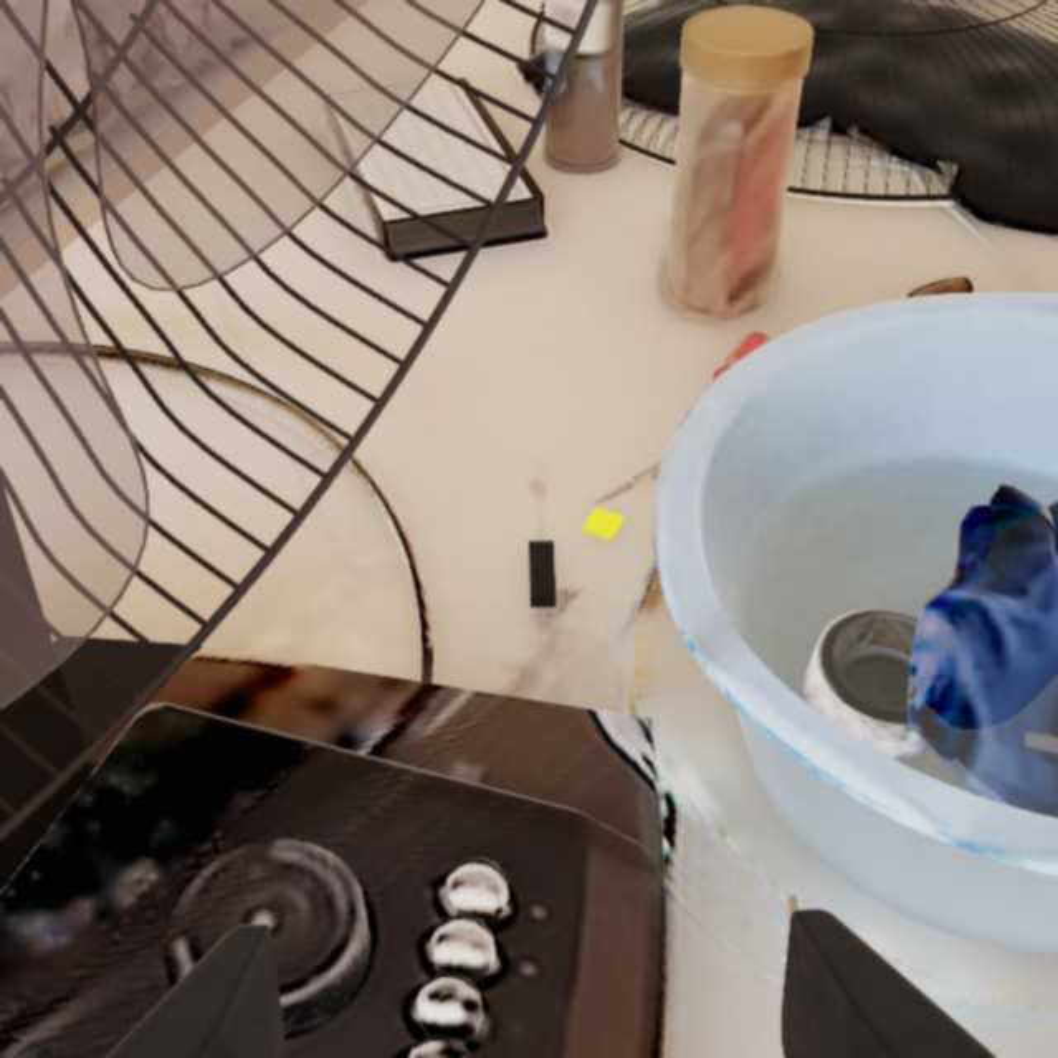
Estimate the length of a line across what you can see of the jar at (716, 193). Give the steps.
Real size ≈ 6.1 cm
Endpoints: (673, 190), (785, 199)
Size in pixels = sqrt((785 - 673)^2 + (199 - 190)^2) = 112 px
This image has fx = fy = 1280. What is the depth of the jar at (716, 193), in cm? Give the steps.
Distance from the camera = focal length * real size / size in pixels = 1280 * 6.1 / 112 = 69.7 cm
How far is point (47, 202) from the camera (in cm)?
17.8
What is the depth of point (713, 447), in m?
0.466
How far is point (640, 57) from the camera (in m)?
0.960
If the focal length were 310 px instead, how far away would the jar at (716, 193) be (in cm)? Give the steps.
Distance from the camera = focal length * real size / size in pixels = 310 * 6.1 / 112 = 16.9 cm
